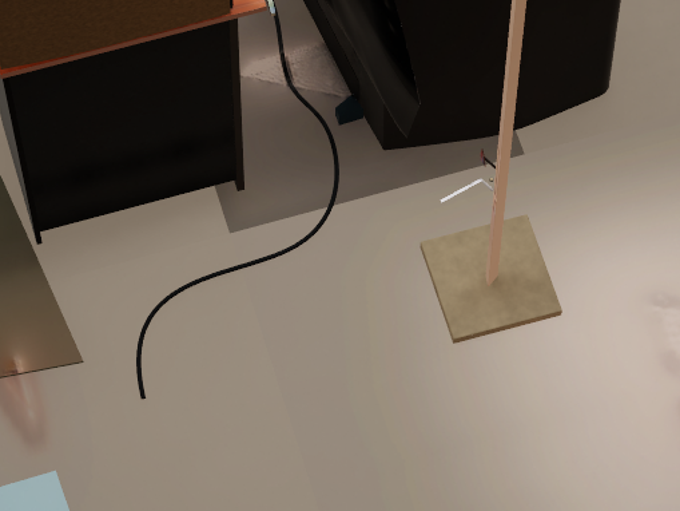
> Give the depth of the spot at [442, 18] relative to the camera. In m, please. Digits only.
4.16
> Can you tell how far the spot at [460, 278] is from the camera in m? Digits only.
4.35
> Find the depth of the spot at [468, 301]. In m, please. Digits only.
4.33
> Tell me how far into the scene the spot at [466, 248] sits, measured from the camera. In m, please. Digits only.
4.38
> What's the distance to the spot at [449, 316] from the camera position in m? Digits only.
4.32
